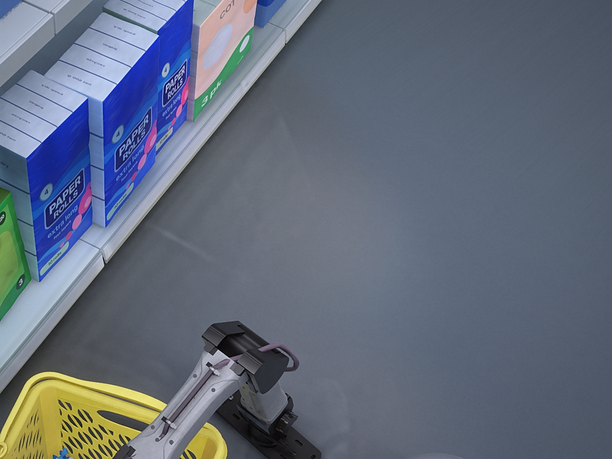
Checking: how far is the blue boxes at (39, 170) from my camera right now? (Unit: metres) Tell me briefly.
The blue boxes at (39, 170) sit 1.64 metres from the camera.
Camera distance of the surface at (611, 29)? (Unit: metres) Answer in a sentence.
Seen from the camera, the surface at (611, 29) lies at a depth of 2.67 metres.
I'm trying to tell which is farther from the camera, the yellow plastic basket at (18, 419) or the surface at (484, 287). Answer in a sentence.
Seen from the camera, of the yellow plastic basket at (18, 419) and the surface at (484, 287) the further one is the surface at (484, 287).
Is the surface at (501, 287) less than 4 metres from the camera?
Yes.
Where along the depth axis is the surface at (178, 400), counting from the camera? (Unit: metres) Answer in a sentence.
The range from the camera to the surface at (178, 400) is 1.39 metres.
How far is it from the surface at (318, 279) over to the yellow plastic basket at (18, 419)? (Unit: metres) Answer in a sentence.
The vector from the surface at (318, 279) to the yellow plastic basket at (18, 419) has a length of 0.70 metres.
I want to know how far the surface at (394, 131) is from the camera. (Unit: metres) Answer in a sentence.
Relative to the camera, the surface at (394, 131) sits at a depth of 2.34 metres.
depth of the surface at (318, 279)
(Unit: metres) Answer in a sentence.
The distance between the lens and the surface at (318, 279) is 2.06 metres.
